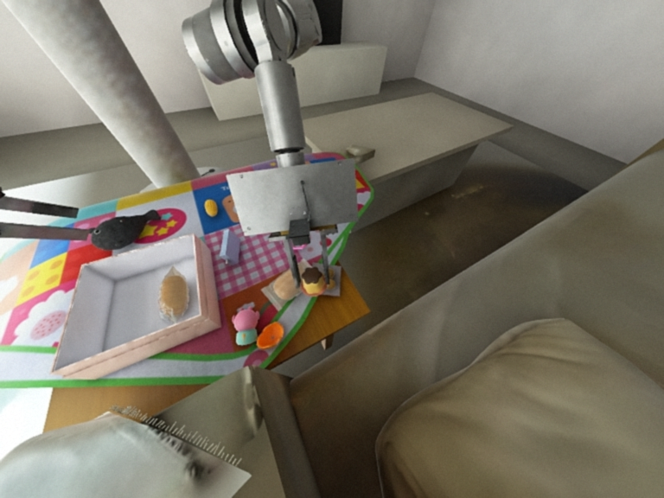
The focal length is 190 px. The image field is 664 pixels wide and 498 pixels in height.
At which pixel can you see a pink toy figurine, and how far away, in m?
(248, 316), 0.338 m

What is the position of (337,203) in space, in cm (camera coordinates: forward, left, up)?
(26.6, -0.8, 6.2)

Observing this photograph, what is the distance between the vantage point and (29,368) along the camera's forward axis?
1.045ft

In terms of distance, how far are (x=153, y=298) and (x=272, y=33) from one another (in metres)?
0.47

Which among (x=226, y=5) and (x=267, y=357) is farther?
(x=267, y=357)

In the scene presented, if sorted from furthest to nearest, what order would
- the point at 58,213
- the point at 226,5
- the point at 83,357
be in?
the point at 58,213 > the point at 83,357 > the point at 226,5

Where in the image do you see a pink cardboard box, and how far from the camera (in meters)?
(92, 349), 0.317 meters

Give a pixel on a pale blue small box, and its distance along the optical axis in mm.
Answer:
[233, 246], 440 mm

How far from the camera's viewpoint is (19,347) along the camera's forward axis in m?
0.34

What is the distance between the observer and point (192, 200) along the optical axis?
560 mm

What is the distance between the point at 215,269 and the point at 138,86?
1.876 ft

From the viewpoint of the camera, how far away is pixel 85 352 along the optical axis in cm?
30.6

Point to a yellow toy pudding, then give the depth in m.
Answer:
(312, 275), 0.317 m

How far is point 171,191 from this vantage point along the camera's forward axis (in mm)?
578

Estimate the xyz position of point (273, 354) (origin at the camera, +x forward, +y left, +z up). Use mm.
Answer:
(332, 100, -181)

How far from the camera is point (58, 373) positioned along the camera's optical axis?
0.27 m

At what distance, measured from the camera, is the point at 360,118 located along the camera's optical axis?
3.545 feet

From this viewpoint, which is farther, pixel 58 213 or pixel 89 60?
pixel 89 60

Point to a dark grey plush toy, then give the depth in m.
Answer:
(117,235), 0.427 m

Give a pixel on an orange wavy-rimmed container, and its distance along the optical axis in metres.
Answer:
[263, 338], 0.347 metres

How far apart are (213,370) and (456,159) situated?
4.918 feet

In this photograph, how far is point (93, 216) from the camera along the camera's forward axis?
51.1 cm

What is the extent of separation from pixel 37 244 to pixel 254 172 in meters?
0.67
